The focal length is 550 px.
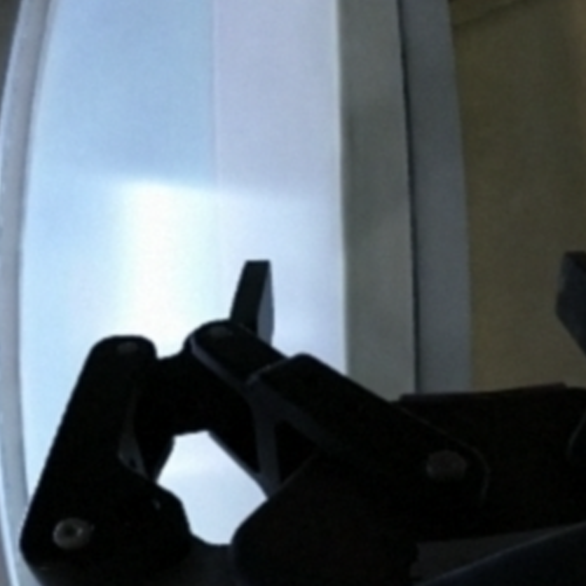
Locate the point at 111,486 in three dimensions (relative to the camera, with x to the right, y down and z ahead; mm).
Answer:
(-26, 28, 74)

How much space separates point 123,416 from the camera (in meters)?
0.090

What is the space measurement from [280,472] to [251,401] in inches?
0.57

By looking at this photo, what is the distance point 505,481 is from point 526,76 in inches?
44.19

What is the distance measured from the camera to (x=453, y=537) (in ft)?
0.216

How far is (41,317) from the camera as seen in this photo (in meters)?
0.706

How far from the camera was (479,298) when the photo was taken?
3.661 ft

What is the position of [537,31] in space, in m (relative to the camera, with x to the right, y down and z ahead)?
(0.501, -0.525, 0.959)

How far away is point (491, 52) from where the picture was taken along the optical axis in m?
1.062

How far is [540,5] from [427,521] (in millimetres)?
1178

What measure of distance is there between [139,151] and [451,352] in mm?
259

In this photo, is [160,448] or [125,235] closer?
[160,448]

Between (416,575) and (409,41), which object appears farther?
(409,41)

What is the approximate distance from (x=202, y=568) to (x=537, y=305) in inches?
41.17

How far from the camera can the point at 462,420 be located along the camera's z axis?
0.288 ft

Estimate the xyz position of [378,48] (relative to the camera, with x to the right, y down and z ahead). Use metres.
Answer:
(0.034, -0.097, 0.202)

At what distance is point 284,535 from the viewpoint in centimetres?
6.9

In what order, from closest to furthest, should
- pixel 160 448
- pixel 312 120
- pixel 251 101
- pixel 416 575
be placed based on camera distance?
pixel 416 575
pixel 160 448
pixel 312 120
pixel 251 101

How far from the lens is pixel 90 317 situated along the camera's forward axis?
471 mm

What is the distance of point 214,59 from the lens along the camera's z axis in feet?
0.906

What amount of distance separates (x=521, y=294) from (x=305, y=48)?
94.1 cm

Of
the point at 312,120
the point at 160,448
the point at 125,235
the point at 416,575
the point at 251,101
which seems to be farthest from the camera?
the point at 125,235
